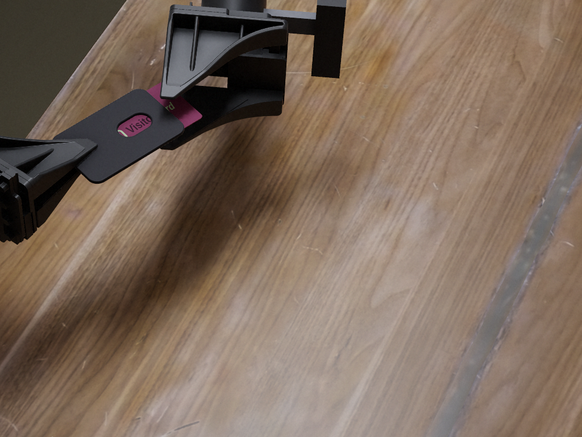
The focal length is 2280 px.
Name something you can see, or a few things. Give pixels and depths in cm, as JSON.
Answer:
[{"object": "card holder", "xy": [106, 157], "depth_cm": 187.0}]

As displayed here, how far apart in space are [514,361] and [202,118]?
338mm

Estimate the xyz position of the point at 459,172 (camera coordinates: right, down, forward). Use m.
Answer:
(0.153, -0.042, 2.074)

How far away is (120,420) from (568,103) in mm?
541

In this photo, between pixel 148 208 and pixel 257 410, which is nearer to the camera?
pixel 257 410

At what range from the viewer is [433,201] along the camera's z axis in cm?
205.2

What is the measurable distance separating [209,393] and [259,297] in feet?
0.363

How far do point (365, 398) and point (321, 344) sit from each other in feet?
0.218

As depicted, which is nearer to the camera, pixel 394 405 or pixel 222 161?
pixel 394 405

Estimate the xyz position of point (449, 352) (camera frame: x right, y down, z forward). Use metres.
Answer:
(0.135, 0.114, 1.942)

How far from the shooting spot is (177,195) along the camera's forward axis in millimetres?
2052

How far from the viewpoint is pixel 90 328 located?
1954 mm

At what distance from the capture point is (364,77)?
84.67 inches

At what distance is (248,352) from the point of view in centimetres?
193.9

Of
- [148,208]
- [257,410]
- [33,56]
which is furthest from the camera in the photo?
[33,56]

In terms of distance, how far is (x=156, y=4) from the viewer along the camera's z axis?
2210 millimetres

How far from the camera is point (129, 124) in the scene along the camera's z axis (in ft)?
6.224

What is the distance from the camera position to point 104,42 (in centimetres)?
217.6
